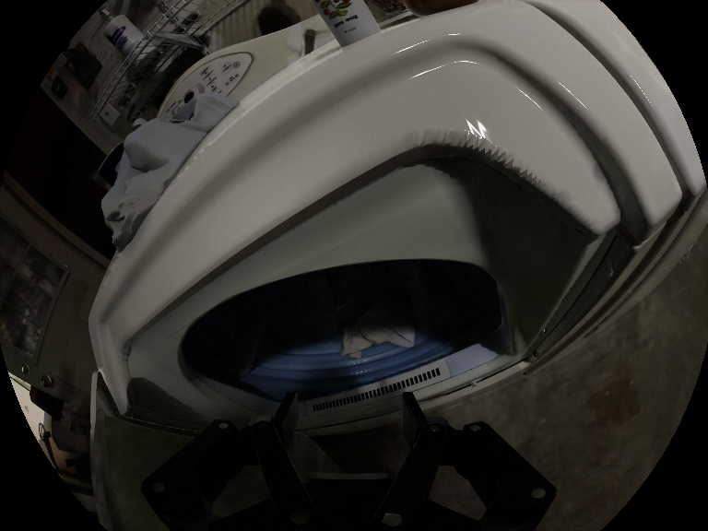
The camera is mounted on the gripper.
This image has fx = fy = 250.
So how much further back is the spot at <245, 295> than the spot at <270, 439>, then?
0.545 meters

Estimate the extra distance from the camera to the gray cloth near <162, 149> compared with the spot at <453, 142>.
0.110 meters

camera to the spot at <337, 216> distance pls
0.145 meters

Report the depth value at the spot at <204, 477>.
0.064 meters

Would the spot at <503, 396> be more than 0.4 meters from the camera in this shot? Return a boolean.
True

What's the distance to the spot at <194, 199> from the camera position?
0.144 meters

